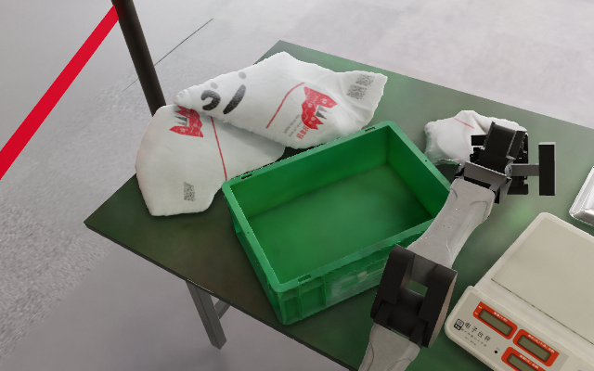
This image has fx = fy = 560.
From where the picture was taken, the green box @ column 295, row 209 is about 1.22 m away.
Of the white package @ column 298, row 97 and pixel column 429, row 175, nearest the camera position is pixel column 429, row 175.
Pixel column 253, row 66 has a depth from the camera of 1.52 m.
